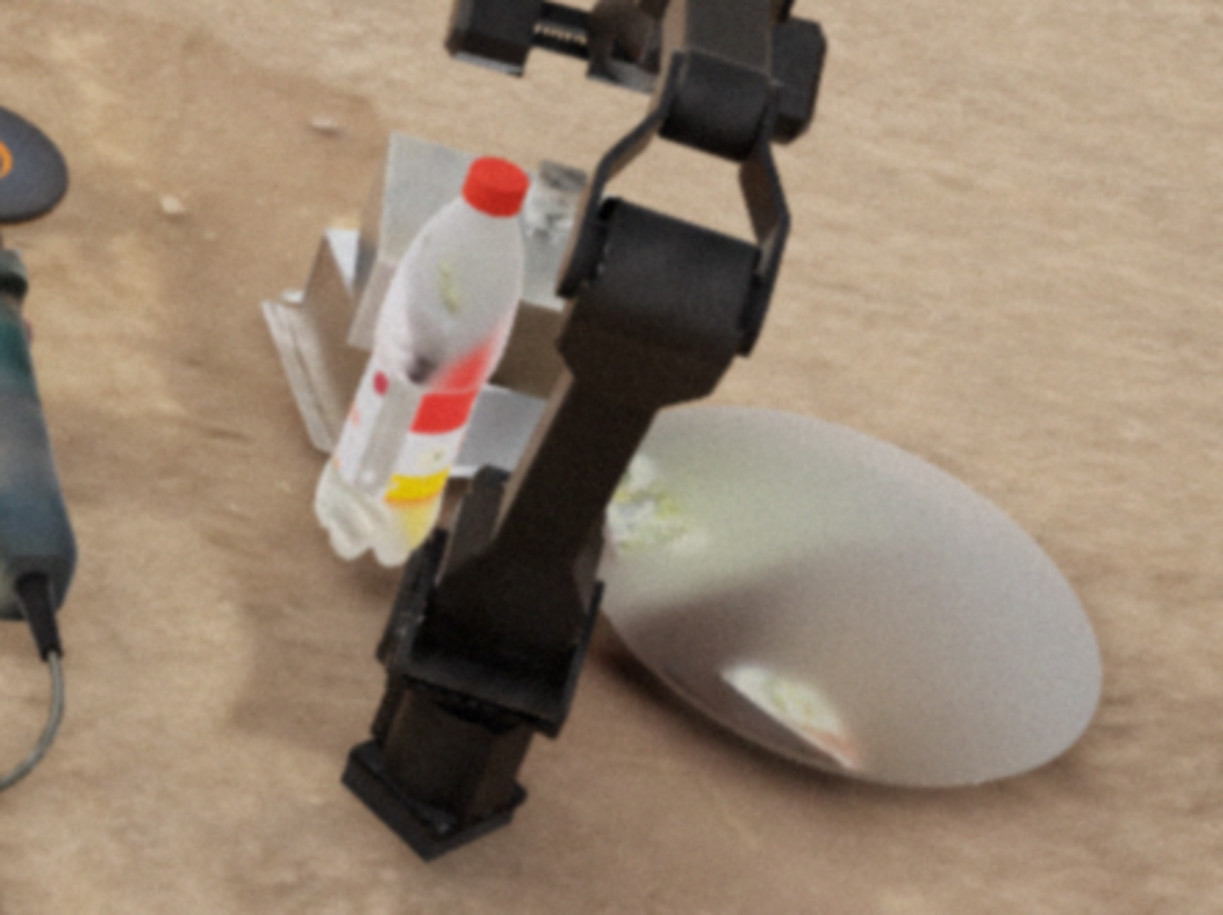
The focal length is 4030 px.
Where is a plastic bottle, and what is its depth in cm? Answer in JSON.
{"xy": [431, 403], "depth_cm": 198.0}
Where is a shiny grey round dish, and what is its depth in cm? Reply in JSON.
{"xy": [736, 603], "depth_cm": 205.2}
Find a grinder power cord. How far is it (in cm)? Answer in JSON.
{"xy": [59, 677], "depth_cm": 185.4}
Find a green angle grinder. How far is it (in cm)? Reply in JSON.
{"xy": [6, 162], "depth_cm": 206.0}
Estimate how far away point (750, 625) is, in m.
2.04
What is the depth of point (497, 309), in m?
1.95
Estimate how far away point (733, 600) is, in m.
2.05
